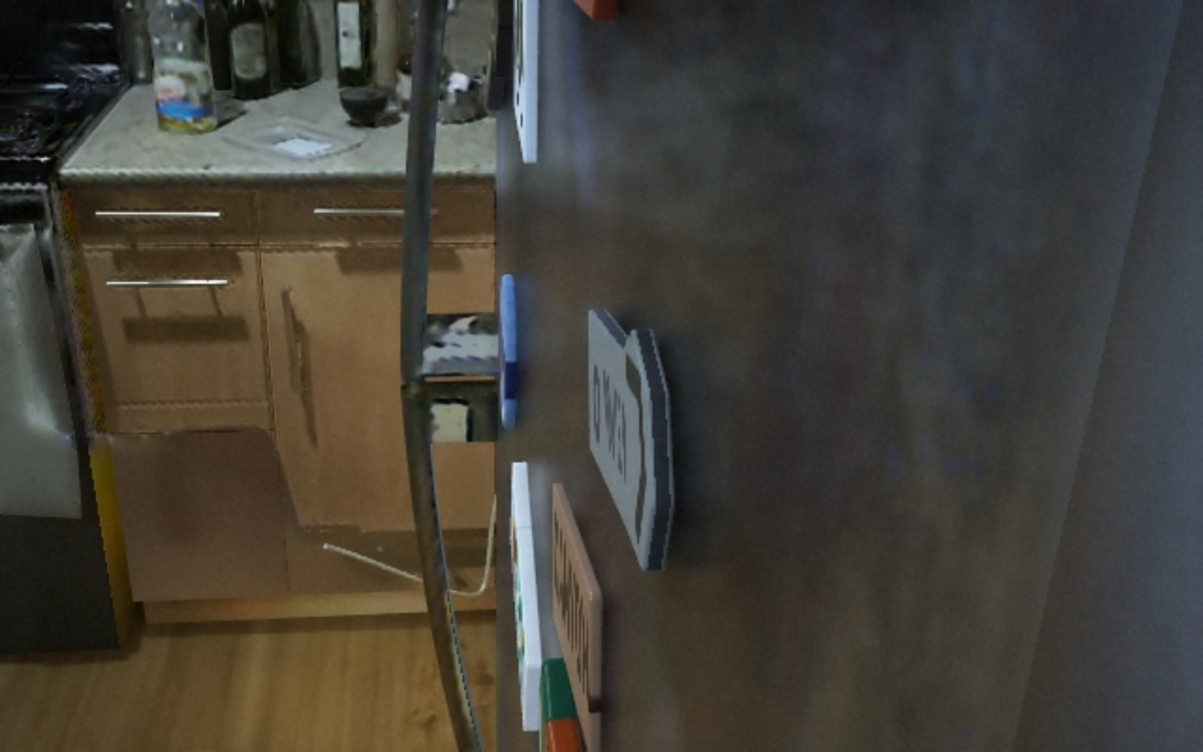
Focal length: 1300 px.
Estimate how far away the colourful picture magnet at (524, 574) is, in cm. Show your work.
Physical size ≈ 10.5 cm
Endpoints: (517, 462), (535, 730)
Size in pixels = √((535 − 517)² + (730 − 462)²) = 269 px
Depth = focal length × physical size ÷ size in pixels = 1300 × 10.5 ÷ 269 = 50.7 cm
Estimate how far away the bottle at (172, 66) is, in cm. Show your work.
Physical size ≈ 8.4 cm
Endpoints: (154, 69), (206, 63)
Size in pixels = √((206 − 154)² + (69 − 63)²) = 52 px
Depth = focal length × physical size ÷ size in pixels = 1300 × 8.4 ÷ 52 = 210.0 cm
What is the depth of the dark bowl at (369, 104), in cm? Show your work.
Physical size ≈ 8.3 cm
Endpoints: (340, 104), (389, 104)
Size in pixels = 389 − 340 = 49 px
Depth = focal length × physical size ÷ size in pixels = 1300 × 8.3 ÷ 49 = 220.2 cm
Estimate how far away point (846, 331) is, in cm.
12.4
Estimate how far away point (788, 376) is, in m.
0.145
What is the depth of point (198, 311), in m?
2.127
